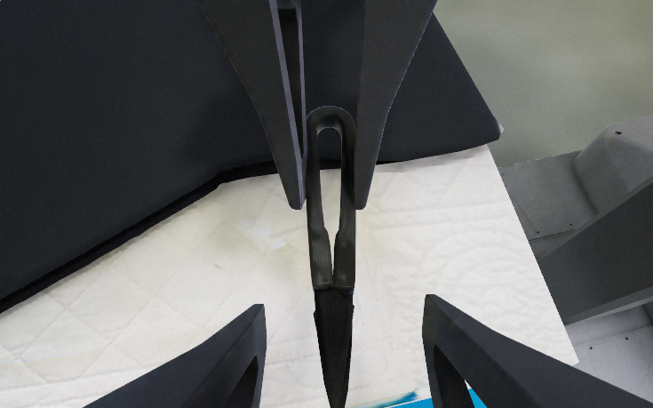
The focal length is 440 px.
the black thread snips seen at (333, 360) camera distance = 0.118m
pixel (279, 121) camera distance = 0.116m
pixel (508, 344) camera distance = 0.082m
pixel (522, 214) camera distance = 0.819m
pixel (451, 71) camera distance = 0.275m
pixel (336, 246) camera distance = 0.132m
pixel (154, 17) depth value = 0.294m
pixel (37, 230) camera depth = 0.232m
